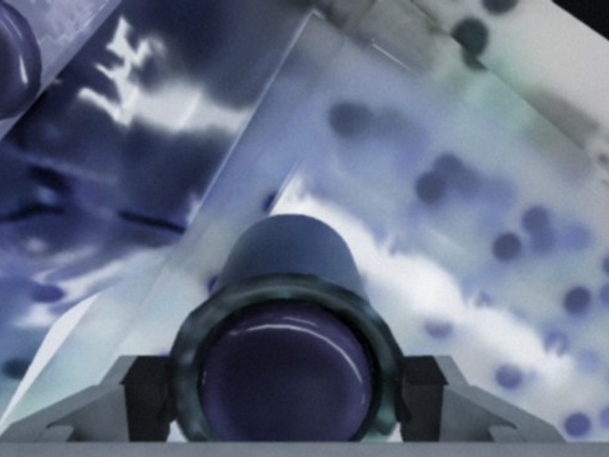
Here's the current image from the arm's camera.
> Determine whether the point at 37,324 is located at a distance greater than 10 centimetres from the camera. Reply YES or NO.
YES
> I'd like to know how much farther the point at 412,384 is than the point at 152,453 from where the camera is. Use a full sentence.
The camera's distance to the point at 412,384 is greater than its distance to the point at 152,453 by 3.7 centimetres.
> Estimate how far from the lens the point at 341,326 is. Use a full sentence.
Judging by eye, the point at 341,326 is 13.0 centimetres from the camera.
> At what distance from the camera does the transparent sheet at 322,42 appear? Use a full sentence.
Judging by eye, the transparent sheet at 322,42 is 21.1 centimetres from the camera.
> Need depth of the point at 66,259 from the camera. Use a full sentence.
From the viewpoint of this photo, the point at 66,259 is 22.2 centimetres away.
